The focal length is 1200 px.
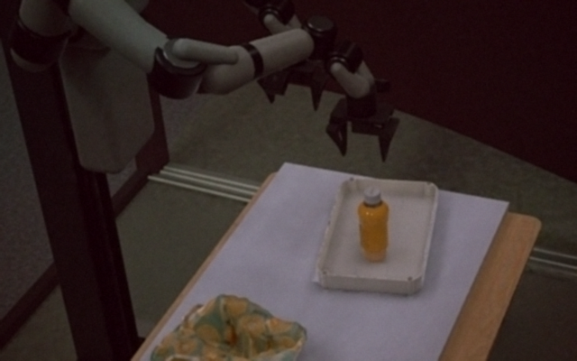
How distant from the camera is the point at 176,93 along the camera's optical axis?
191.8 centimetres

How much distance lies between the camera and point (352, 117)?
2.122m

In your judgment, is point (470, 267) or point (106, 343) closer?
point (470, 267)

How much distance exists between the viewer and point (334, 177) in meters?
2.563

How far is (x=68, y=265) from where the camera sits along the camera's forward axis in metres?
2.535

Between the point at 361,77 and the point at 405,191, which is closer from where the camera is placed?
the point at 361,77

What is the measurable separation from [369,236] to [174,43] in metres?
0.578

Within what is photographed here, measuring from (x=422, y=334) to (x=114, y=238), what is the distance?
0.749 m

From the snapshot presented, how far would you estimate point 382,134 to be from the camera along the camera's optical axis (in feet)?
6.932

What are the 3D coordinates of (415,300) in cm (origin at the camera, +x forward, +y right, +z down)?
(221.4, 23.4, 22.2)

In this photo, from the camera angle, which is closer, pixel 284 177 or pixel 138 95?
pixel 138 95

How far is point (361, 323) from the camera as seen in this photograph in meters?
2.175

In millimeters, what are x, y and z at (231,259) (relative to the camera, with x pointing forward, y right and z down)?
(2358, -113, 155)

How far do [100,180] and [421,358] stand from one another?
2.586 feet

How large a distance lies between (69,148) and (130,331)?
542mm

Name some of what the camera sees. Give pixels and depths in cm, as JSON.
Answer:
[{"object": "orange juice bottle", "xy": [376, 250], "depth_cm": 227.2}]

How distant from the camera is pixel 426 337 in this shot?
213.0 cm

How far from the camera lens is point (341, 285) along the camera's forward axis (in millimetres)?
2246
